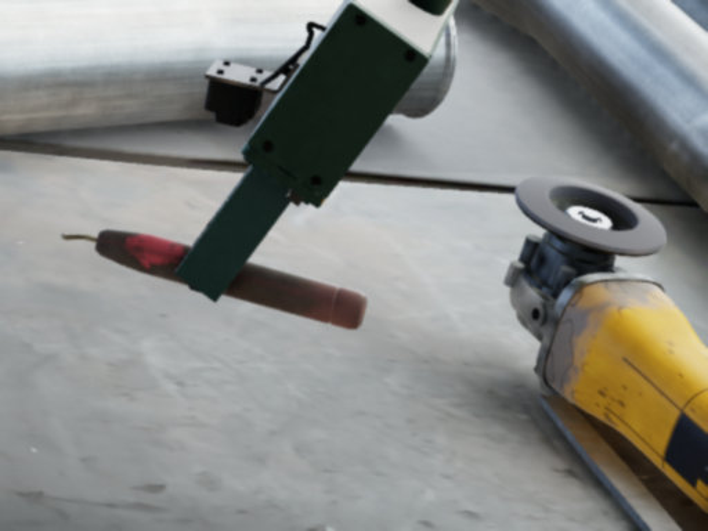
- the flat steel file located at <616, 469> range from camera: 5.0 feet.
- d(the yellow angle grinder located at <562, 275>, the flat steel file located at <616, 469>): 0.4 feet.
- the yellow angle grinder located at <562, 275> camera range: 5.3 feet.
- camera-to-pixel <2, 38> distance: 5.8 feet.
- true distance pixel <21, 346> to pixel <2, 38>: 1.0 feet.
- pixel <296, 430> depth value: 4.9 feet.
- camera range to pixel <137, 516>: 4.5 feet.
- farther target (pixel <20, 176>, pixel <205, 528>): Pixel <20, 176>.
